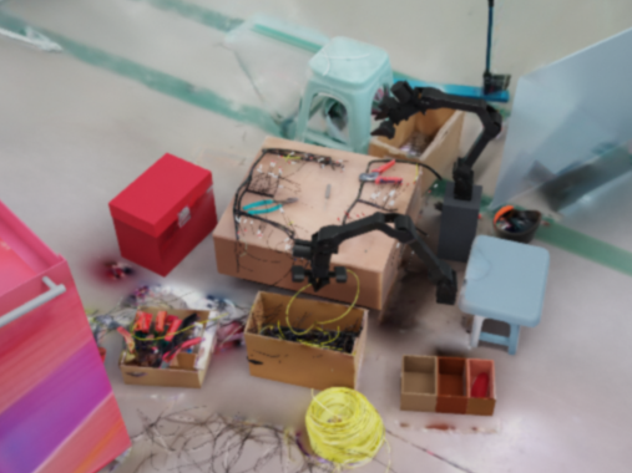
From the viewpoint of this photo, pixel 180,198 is 11.9 feet away.
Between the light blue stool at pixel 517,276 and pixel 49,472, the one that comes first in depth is pixel 49,472.
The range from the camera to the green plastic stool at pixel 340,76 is 12.8 feet.
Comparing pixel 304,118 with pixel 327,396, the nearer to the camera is pixel 327,396.
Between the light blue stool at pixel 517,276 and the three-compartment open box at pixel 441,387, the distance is 1.6 feet.
